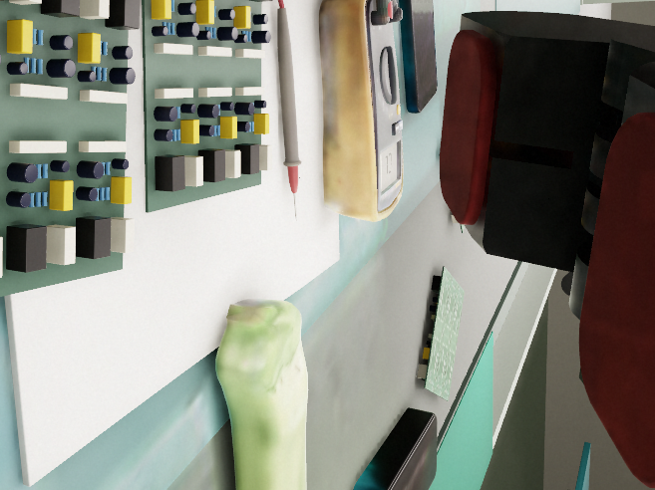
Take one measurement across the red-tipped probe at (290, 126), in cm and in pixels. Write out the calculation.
Real span: about 14.6 cm
Opposite edges: (284, 8), (295, 218)
Span in the image = sqrt((295 - 284)^2 + (218 - 8)^2) = 210 px
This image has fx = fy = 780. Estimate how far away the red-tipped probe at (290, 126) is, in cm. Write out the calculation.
Distance from the camera = focal length * real span / span in the image = 780 * 14.6 / 210 = 54.2 cm
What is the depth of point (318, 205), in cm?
61.0
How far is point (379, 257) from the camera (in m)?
0.766
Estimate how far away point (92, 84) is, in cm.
35.9
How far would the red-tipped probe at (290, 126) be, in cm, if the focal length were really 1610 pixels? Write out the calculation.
Distance from the camera = focal length * real span / span in the image = 1610 * 14.6 / 210 = 111.9 cm
